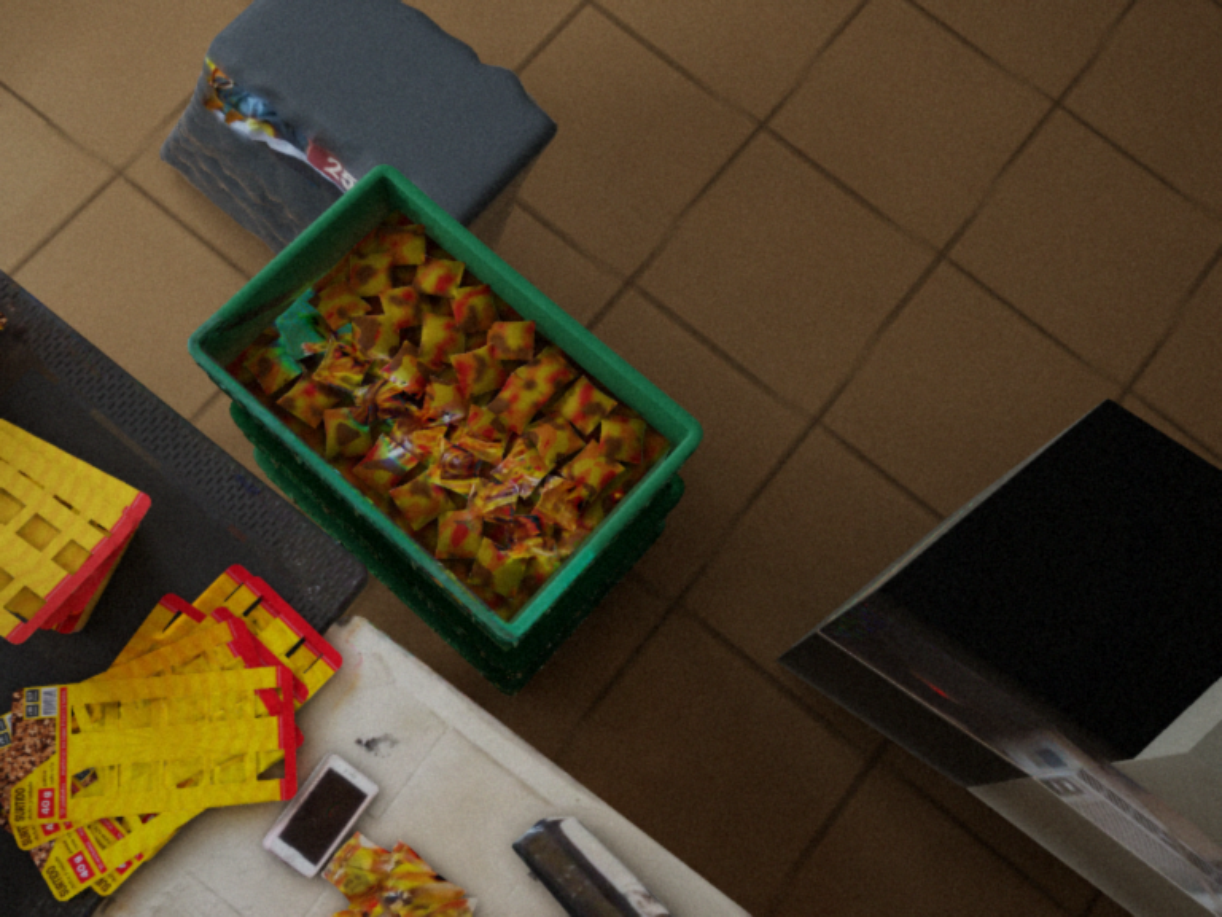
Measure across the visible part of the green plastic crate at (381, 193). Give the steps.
Real size ≈ 61.0 cm
Edges: (286, 247), (609, 544)
Size in the image = sqrt((609 - 286)^2 + (544 - 247)^2) = 439 px
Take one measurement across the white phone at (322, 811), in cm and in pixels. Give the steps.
Real size ≈ 13.6 cm
Edges: (284, 862), (355, 769)
Size in the image = sqrt((355 - 284)^2 + (862 - 769)^2) = 117 px
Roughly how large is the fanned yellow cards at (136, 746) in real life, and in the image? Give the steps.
Real size ≈ 33.5 cm
Edges: (11, 758), (294, 733)
Size in the image = sqrt((294 - 11)^2 + (758 - 733)^2) = 284 px
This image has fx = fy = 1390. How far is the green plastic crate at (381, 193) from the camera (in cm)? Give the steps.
Distance = focal length * real size / size in the image = 1390 * 61.0 / 439 = 193.1 cm
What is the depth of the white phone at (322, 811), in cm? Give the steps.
Distance = focal length * real size / size in the image = 1390 * 13.6 / 117 = 161.6 cm
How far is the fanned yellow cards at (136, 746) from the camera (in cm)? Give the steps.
Distance = focal length * real size / size in the image = 1390 * 33.5 / 284 = 164.0 cm
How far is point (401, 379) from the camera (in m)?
1.942
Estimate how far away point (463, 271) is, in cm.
202.7
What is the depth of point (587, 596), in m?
2.083
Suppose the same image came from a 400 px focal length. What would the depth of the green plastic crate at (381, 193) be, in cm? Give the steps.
Distance = focal length * real size / size in the image = 400 * 61.0 / 439 = 55.6 cm
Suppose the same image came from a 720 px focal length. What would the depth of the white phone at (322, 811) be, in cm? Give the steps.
Distance = focal length * real size / size in the image = 720 * 13.6 / 117 = 83.7 cm
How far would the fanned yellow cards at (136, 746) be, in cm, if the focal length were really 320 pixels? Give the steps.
Distance = focal length * real size / size in the image = 320 * 33.5 / 284 = 37.7 cm
